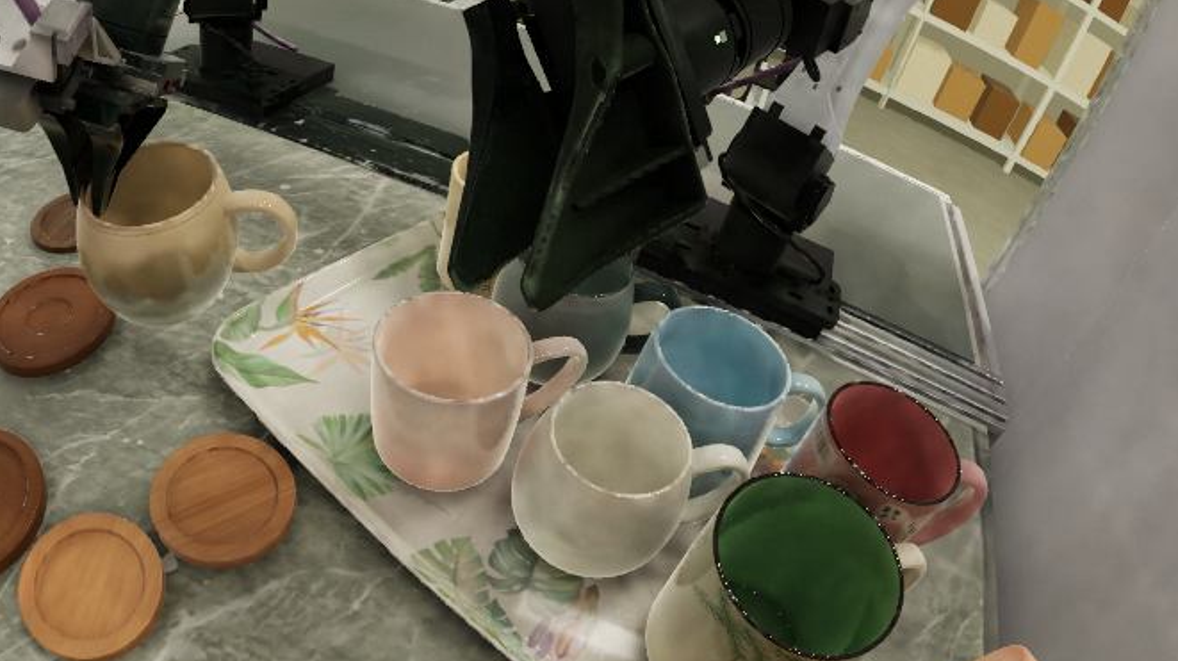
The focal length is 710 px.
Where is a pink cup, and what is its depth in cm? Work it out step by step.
Pixel: (457, 346)
Edges: (380, 457), (511, 313)
Span in the image = √((511 − 380)² + (457 − 313)²) = 195 px
Actual span ≈ 11.3 cm
Distance = focal length × actual span ÷ span in the image = 710 × 11.3 ÷ 195 = 41.1 cm
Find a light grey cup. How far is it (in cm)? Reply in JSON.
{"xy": [605, 501], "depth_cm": 33.6}
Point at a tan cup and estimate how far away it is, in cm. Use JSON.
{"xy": [171, 236], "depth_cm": 33.0}
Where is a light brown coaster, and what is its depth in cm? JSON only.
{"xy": [120, 597], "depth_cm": 30.9}
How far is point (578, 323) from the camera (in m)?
0.444
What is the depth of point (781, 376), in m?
0.442
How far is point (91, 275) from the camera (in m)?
0.331
